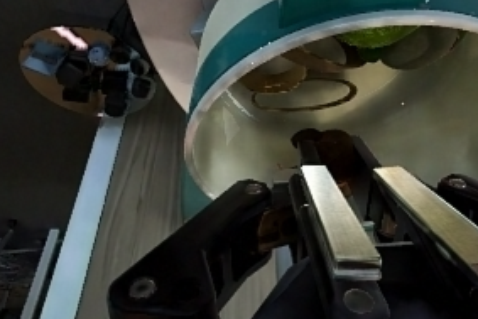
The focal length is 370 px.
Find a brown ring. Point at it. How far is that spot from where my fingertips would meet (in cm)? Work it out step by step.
Where the fingertips would meet: pixel (328, 155), depth ~ 17.4 cm
Brown ring: pixel (294, 75), depth ~ 17.1 cm
Forward = object depth - fingertip depth = 17.1 - 17.4 = -0.3 cm
Right of the fingertips ~ -1.6 cm
Down from the fingertips ~ -3.7 cm
Straight-line distance = sqrt(forward**2 + right**2 + down**2) = sqrt((-0.3)**2 + (-1.6)**2 + (-3.7)**2) = 4.0 cm
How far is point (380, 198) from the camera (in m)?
0.130
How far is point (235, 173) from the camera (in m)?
0.170
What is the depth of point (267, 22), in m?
0.099
